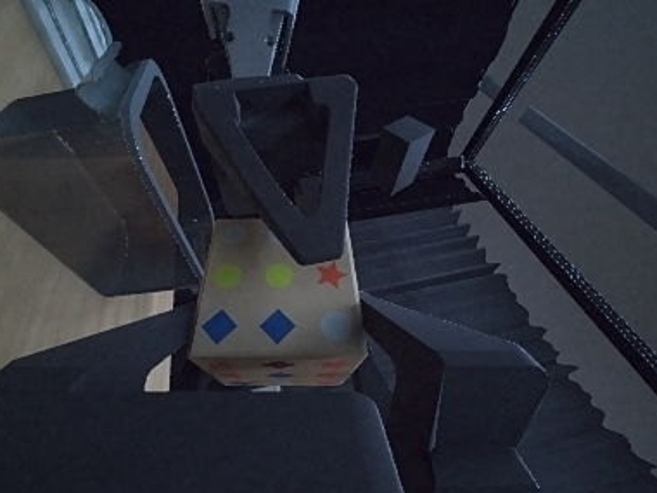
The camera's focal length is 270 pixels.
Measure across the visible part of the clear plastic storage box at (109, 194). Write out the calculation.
Real size ~ 18.9 cm
Endpoints: (34, 239), (190, 147)
Size in pixels = sqrt((190 - 34)**2 + (239 - 147)**2) = 181 px
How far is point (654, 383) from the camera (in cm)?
99.0
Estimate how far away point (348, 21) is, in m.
1.138
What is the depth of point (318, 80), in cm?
10.6
